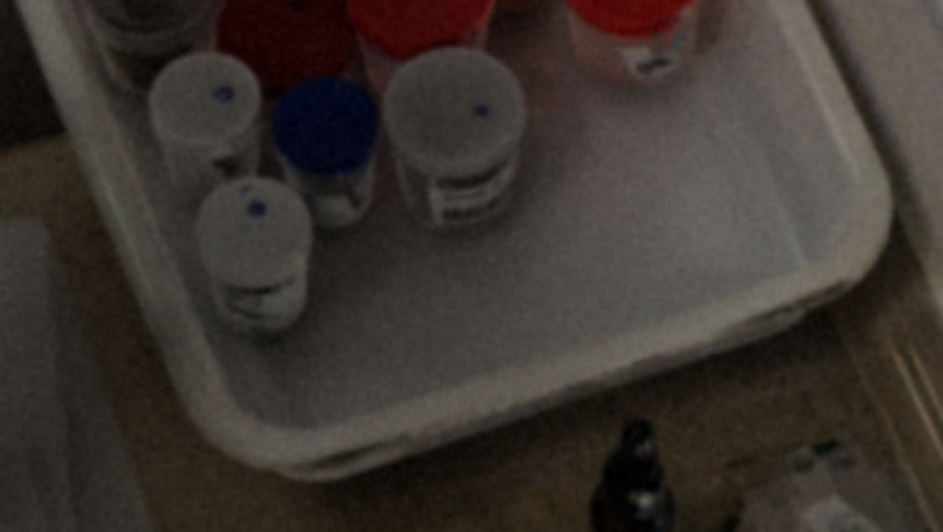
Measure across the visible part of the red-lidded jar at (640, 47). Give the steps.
Real span ≈ 4.5 cm
Edges: (576, 46), (692, 49)
Apparent span = √((692 - 576)² + (49 - 46)²) = 116 px
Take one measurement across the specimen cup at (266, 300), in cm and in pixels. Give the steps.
Real span ≈ 3.3 cm
Edges: (217, 306), (305, 296)
Apparent span = √((305 - 217)² + (306 - 296)²) = 89 px
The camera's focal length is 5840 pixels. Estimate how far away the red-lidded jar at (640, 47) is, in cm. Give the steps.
Distance from the camera = focal length · real span / apparent span = 5840 · 4.5 / 116 = 226.6 cm
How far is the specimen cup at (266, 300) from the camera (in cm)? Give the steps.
Distance from the camera = focal length · real span / apparent span = 5840 · 3.3 / 89 = 216.5 cm
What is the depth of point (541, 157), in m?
2.248
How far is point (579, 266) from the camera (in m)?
2.221
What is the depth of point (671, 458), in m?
2.176
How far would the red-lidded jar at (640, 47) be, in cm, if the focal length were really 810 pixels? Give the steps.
Distance from the camera = focal length · real span / apparent span = 810 · 4.5 / 116 = 31.4 cm
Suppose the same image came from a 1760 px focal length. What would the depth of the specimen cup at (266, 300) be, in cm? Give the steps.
Distance from the camera = focal length · real span / apparent span = 1760 · 3.3 / 89 = 65.3 cm
